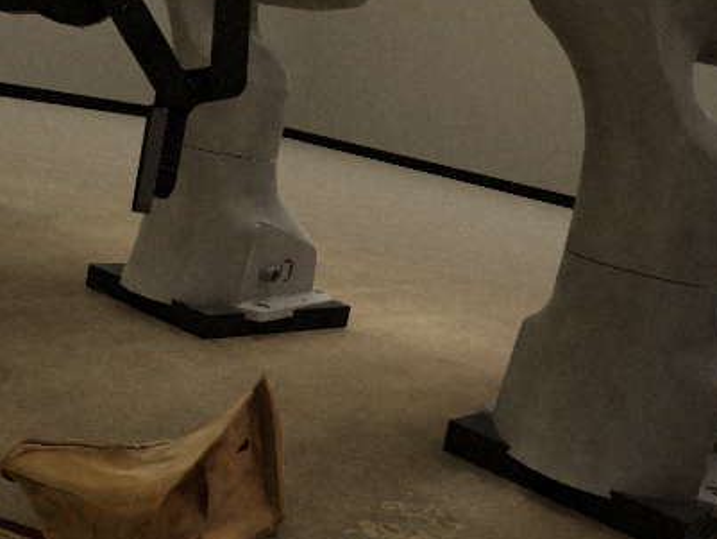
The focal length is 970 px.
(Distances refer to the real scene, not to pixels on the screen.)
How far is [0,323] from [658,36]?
52.9 cm

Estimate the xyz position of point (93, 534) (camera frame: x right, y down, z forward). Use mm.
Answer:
(-106, 106, 387)

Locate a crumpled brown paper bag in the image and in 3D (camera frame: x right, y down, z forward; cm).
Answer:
(122,529), at (-9.4, 10.3, 38.4)

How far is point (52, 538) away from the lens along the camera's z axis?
39.2 centimetres

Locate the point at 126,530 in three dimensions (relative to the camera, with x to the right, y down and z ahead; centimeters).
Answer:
(-9.3, 10.4, 38.4)

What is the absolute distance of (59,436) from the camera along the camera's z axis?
570 millimetres

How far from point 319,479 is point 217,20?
343 millimetres

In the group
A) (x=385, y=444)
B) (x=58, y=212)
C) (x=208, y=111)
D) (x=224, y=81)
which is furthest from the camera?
(x=58, y=212)

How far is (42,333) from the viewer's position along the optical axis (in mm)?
756

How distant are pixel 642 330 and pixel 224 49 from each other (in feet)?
1.248

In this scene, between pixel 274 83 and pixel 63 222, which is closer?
pixel 274 83

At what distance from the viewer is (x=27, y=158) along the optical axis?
1.801 m

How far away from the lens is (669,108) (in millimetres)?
592

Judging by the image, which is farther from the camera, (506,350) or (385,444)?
(506,350)

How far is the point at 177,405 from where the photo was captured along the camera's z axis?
0.665 m

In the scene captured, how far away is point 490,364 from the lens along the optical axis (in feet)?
3.211

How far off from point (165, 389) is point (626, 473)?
1.044 ft

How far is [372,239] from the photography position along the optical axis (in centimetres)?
170.6
